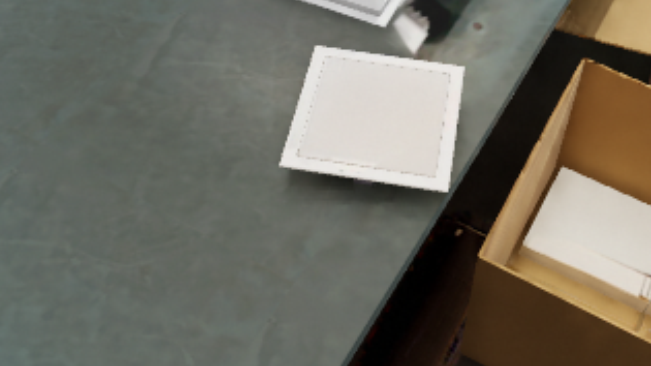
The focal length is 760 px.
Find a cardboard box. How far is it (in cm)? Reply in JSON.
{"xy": [552, 336], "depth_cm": 90.6}
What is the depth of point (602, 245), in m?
1.150
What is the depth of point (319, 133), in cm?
67.6
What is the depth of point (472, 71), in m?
0.774
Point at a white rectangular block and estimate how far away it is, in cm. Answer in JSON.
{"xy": [643, 238], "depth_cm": 115.9}
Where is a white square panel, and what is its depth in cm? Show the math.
Position in the image: (395, 131)
Opposite edges: (312, 106), (442, 126)
Apparent size = √((442 - 312)² + (126 - 106)²) = 132 px
Physical size ≈ 12.0 cm
Distance from the camera = focal length · physical size / apparent size = 760 · 12.0 / 132 = 69.1 cm
